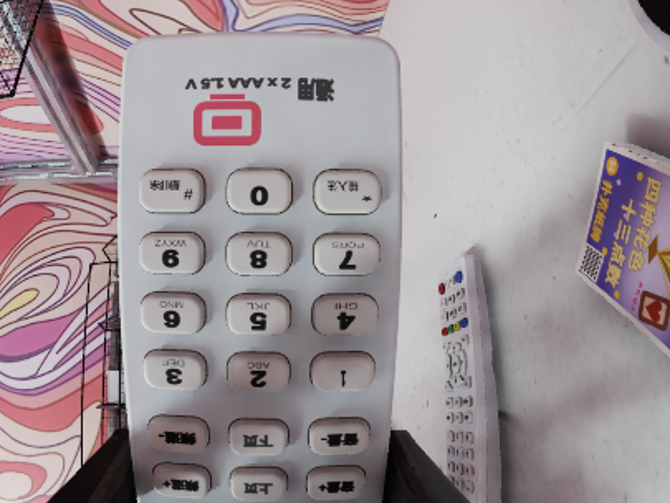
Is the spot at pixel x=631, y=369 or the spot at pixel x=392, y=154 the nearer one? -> The spot at pixel x=392, y=154.
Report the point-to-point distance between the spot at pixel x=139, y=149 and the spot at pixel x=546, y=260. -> 221 millimetres.
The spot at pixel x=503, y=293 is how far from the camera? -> 282 millimetres.
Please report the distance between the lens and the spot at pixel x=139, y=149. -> 73 millimetres.
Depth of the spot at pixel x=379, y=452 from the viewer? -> 84 millimetres.
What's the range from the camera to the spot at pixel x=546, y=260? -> 237 millimetres.
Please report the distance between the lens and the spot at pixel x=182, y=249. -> 73 millimetres.
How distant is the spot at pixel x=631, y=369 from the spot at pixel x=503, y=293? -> 116 millimetres.
